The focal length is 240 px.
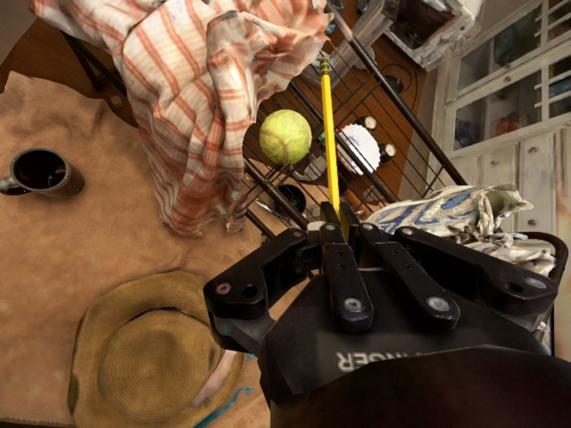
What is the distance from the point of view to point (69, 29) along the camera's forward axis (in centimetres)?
28.4

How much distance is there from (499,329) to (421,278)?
2.4 cm

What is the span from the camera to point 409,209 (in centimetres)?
32.6

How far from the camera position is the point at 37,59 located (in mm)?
483

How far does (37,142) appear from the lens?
0.467m

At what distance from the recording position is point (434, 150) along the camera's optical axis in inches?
16.84

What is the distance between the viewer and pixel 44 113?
0.463 metres

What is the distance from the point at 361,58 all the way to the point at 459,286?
0.412 metres

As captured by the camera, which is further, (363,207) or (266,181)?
(363,207)

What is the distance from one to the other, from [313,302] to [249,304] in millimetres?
22

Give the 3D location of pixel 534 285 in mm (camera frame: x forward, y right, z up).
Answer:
(83, 88, -25)

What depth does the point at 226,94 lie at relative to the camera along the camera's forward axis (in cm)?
22.4

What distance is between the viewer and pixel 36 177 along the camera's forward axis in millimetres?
436

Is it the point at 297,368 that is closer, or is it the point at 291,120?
the point at 297,368

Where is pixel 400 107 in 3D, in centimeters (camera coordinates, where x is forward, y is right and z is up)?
(41.2, 20.0, 18.6)

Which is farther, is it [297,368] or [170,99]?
[170,99]

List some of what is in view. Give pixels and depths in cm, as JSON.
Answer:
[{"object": "tennis ball", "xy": [277, 133], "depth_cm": 26.1}, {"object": "shoe rack", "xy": [347, 35], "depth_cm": 38.3}, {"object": "yellow pencil", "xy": [326, 109], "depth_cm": 17.6}]

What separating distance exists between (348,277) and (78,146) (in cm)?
62.7
